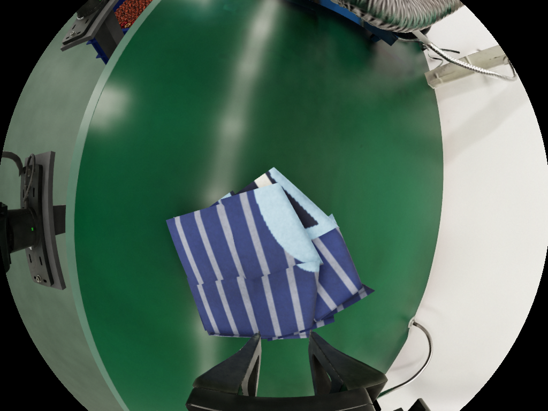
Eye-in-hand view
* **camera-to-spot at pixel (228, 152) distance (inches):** 9.0
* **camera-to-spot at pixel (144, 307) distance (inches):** 7.9
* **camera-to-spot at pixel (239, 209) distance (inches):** 6.7
